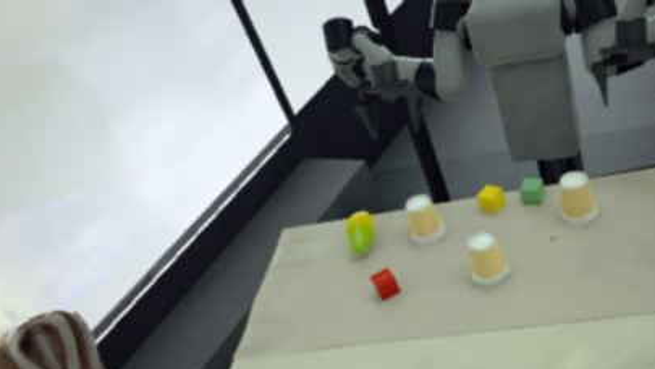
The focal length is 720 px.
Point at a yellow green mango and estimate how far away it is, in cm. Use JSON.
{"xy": [358, 240], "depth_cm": 147.7}
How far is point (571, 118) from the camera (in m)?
1.65
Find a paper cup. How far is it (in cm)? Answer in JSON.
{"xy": [573, 188], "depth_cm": 133.0}
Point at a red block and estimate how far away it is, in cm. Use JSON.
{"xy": [380, 285], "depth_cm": 135.6}
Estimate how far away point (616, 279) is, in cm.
124.0
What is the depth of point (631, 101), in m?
3.04
